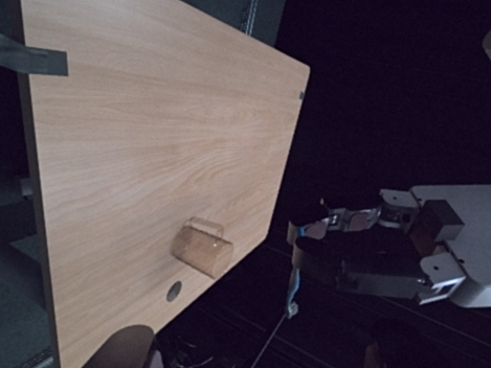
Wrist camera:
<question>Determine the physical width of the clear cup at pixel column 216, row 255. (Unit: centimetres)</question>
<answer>The clear cup at pixel column 216, row 255 has a width of 12.0 centimetres.</answer>
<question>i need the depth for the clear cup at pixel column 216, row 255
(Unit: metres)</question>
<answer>Seen from the camera, the clear cup at pixel column 216, row 255 lies at a depth of 0.525 metres.</answer>
